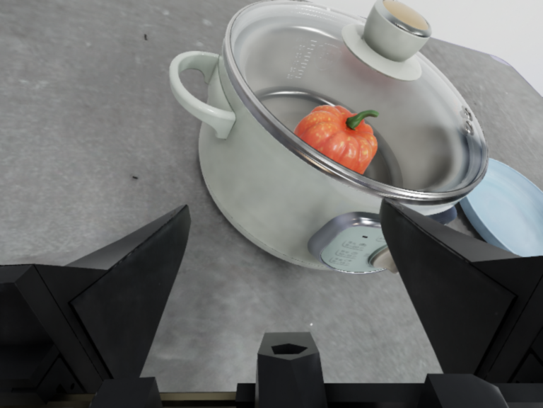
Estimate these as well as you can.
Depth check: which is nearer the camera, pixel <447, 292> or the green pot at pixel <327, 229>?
Pixel <447, 292>.
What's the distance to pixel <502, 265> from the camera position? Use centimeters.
6.8 centimetres.
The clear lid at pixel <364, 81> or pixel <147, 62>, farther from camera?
Pixel <147, 62>.
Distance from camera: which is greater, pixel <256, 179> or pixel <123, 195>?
Pixel <123, 195>.
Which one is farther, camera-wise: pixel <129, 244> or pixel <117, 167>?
Pixel <117, 167>.
